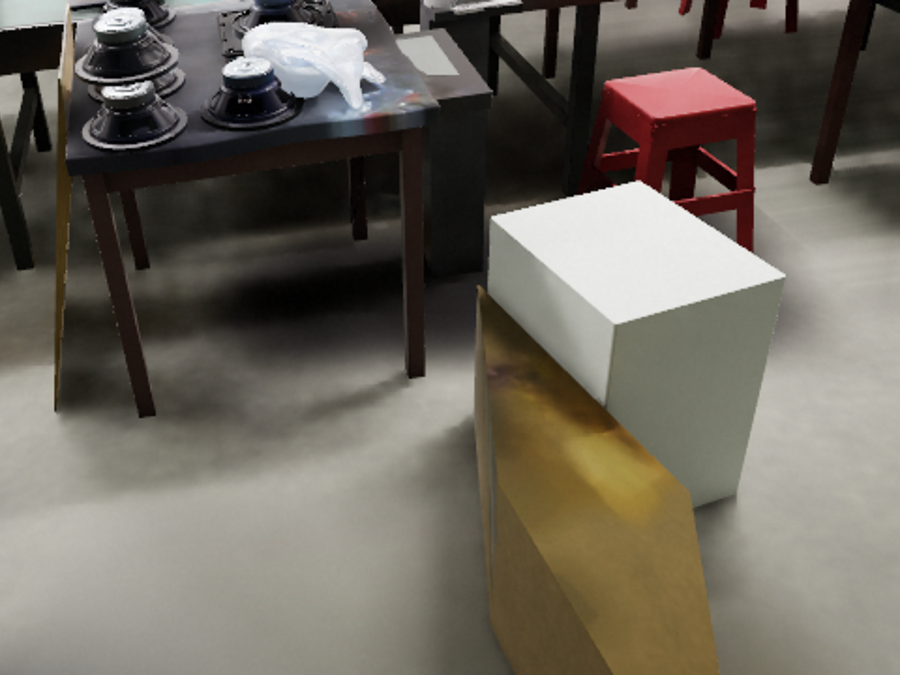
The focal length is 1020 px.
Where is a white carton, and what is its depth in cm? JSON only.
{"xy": [645, 351], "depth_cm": 171.7}
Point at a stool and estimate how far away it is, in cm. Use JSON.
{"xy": [692, 96], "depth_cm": 258.6}
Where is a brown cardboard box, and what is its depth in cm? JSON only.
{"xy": [606, 569], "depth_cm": 144.8}
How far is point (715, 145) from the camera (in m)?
3.332
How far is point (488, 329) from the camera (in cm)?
196.2
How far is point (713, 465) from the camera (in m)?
1.947
